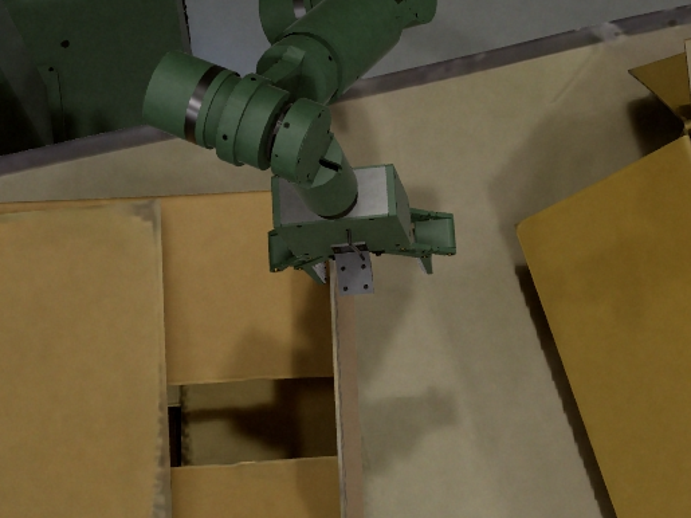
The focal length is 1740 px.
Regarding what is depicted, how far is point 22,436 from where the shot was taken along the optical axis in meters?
1.614

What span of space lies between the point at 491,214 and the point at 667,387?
312 mm

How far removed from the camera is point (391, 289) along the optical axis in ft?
5.959

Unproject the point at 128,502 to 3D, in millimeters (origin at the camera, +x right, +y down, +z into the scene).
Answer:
(-199, 223, 1598)

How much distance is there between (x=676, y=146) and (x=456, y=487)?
1.371ft

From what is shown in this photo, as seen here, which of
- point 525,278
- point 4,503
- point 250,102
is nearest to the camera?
point 250,102

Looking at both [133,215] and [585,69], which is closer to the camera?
[133,215]

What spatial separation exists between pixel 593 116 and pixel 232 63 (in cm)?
108.4

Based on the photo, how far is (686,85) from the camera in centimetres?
168.7

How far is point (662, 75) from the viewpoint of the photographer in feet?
5.693

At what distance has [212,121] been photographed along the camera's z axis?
1.150m

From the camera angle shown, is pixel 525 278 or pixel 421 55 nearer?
pixel 525 278

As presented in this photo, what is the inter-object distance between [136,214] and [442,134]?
0.370 metres

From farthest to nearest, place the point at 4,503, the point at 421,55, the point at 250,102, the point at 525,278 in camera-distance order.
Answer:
the point at 421,55 → the point at 525,278 → the point at 4,503 → the point at 250,102

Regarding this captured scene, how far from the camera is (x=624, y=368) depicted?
5.390ft

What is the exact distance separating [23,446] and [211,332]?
0.205 m

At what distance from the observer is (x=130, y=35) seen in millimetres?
2487

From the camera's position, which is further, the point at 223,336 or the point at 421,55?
the point at 421,55

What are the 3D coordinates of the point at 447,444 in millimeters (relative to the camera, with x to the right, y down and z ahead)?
(104, 189, 1773)

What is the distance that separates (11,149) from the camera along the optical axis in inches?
90.53

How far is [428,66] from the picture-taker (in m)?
1.879

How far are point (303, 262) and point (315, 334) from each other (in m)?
0.267

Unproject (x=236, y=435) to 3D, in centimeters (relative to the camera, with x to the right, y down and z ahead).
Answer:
(-10.9, 17.7, 175.1)
